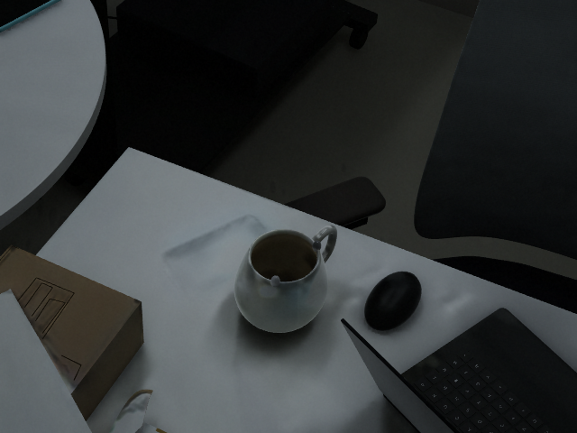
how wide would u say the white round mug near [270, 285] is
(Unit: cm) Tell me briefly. 11cm, roughly.
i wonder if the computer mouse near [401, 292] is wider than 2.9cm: yes
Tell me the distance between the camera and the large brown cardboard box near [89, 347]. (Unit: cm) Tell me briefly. It's about 121cm away.
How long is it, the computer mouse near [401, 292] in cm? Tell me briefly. Approximately 9cm.
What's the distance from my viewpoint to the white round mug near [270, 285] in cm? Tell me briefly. The depth is 126cm.
